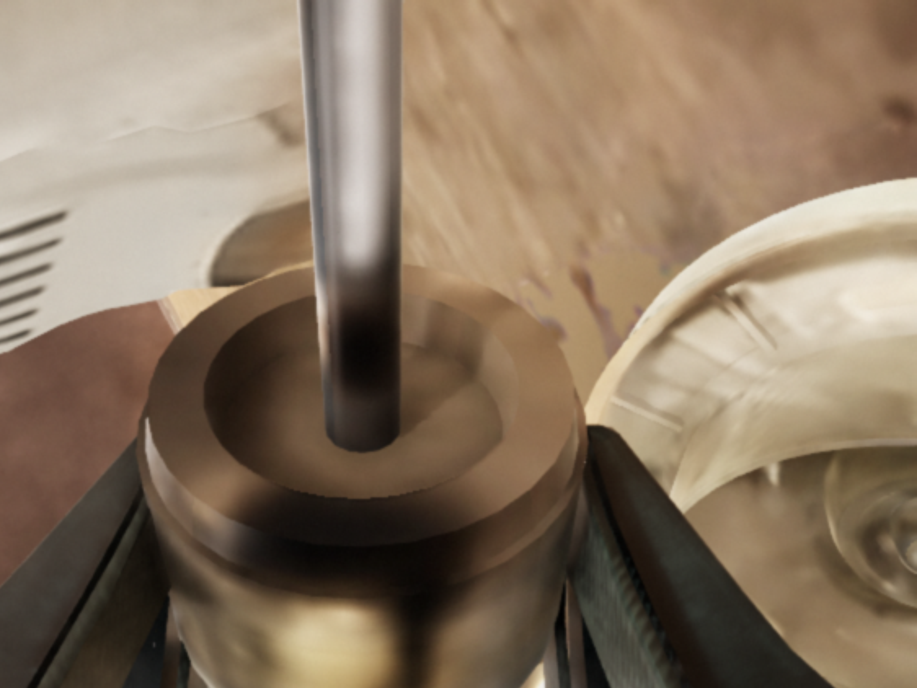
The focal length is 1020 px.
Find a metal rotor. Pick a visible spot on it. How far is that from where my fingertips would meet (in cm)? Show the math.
Where the fingertips would meet: at (370, 477), depth ~ 10.0 cm
Metal rotor: at (323, 458), depth ~ 8.5 cm
Ahead = object depth - fingertip depth = 8.5 - 10.0 = -1.5 cm
Right of the fingertips ~ -0.4 cm
Down from the fingertips ~ -0.3 cm
Total distance = sqrt(ahead**2 + right**2 + down**2) = sqrt((-1.5)**2 + (-0.4)**2 + (-0.3)**2) = 1.6 cm
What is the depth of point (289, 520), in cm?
7.3
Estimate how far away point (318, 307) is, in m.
0.078
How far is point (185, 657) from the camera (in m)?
0.093
